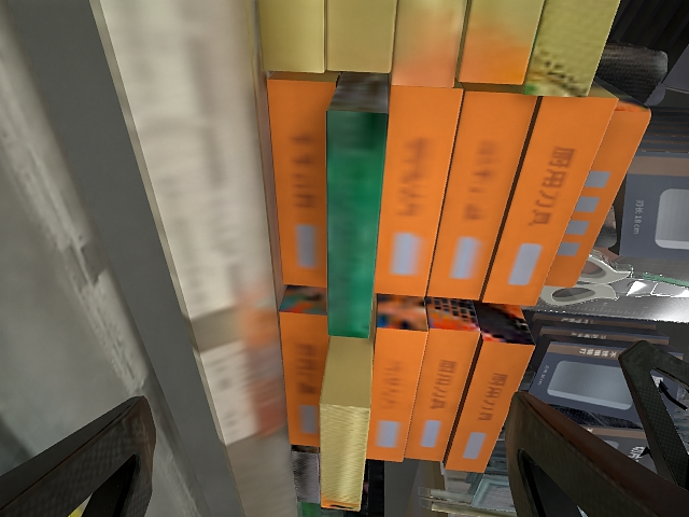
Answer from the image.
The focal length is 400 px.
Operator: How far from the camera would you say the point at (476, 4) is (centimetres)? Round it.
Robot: 14
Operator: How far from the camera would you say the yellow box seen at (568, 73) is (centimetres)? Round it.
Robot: 15
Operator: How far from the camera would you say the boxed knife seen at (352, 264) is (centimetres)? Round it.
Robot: 17
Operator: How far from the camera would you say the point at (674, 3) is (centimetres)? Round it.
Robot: 34
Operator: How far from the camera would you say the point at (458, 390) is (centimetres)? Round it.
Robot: 25
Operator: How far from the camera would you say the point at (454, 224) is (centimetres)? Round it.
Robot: 20
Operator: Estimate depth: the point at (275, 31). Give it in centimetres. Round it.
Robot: 15
